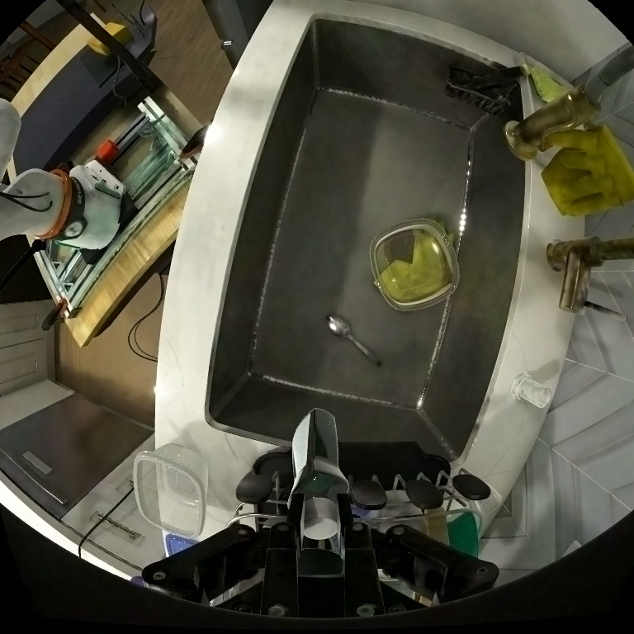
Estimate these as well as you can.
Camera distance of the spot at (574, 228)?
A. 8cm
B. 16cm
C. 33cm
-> C. 33cm
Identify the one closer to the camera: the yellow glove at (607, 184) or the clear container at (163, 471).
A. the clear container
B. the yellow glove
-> B. the yellow glove
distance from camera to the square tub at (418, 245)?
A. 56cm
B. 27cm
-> A. 56cm
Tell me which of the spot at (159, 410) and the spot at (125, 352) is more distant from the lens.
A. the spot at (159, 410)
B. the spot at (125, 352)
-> B. the spot at (125, 352)
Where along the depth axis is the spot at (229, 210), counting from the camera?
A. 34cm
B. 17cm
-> A. 34cm
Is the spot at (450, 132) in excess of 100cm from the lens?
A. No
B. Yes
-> A. No
